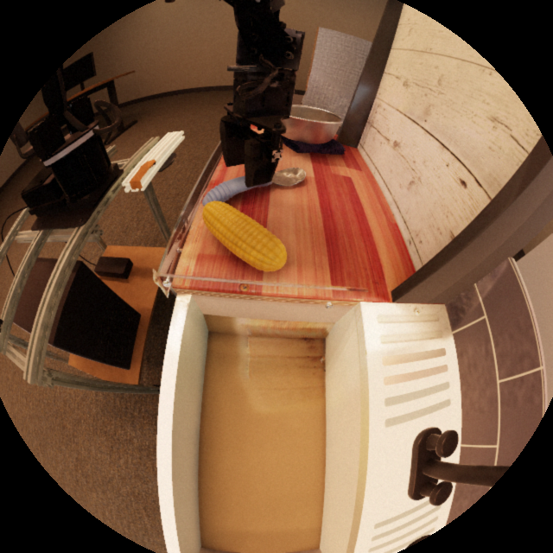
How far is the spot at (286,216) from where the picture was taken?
Approximately 210 mm

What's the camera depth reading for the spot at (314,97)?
Approximately 323 mm

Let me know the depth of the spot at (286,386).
Approximately 220 mm

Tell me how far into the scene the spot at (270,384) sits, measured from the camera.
Approximately 220 mm

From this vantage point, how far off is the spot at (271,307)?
Approximately 185 mm

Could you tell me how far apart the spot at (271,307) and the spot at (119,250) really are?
Approximately 671 mm

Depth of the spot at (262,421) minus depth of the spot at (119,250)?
Approximately -376 mm

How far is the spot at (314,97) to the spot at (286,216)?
Approximately 348 mm

